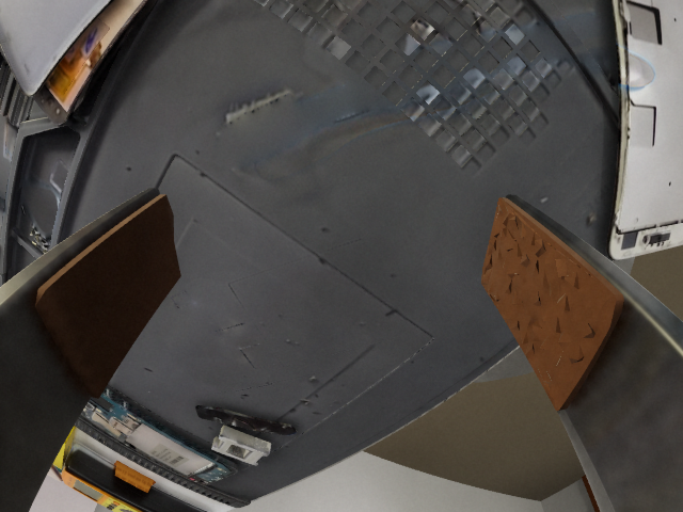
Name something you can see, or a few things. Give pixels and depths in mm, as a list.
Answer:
- circuit board (186, 453): 220 mm
- small whitish block (250, 448): 195 mm

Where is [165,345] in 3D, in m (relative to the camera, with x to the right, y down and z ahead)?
(-0.095, 0.048, 0.167)

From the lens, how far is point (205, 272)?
0.144 meters

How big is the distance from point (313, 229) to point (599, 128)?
0.127 m

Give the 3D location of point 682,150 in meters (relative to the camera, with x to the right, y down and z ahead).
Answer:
(0.161, -0.050, 0.101)

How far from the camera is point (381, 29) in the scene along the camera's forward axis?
99 mm

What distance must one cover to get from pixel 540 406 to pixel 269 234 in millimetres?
1833

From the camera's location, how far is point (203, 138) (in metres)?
0.116

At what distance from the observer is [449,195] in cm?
12.5

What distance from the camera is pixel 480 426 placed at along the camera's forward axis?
148.6cm

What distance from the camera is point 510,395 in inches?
54.02

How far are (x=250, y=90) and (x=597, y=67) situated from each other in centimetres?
13.2

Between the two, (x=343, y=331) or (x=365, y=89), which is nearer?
(x=365, y=89)

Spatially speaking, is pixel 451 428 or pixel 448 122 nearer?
pixel 448 122

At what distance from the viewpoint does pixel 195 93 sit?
10.8 cm

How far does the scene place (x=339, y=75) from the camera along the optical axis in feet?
0.346

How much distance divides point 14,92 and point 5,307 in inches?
6.07

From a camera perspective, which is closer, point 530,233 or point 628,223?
point 530,233
